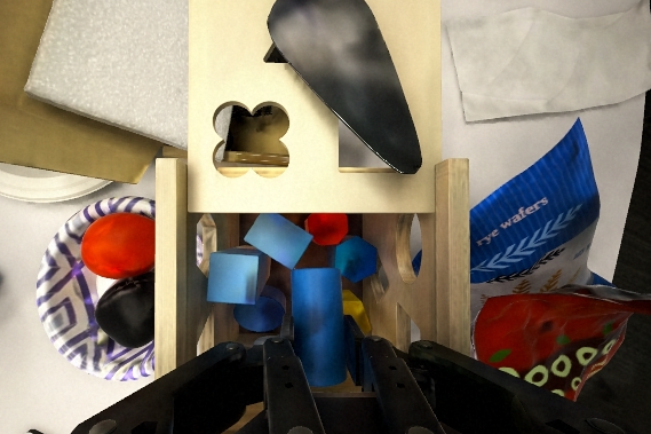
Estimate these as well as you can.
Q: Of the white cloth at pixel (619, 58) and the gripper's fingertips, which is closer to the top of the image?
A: The white cloth at pixel (619, 58).
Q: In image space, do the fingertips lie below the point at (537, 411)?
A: No.
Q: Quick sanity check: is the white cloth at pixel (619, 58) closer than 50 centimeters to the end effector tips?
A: Yes.
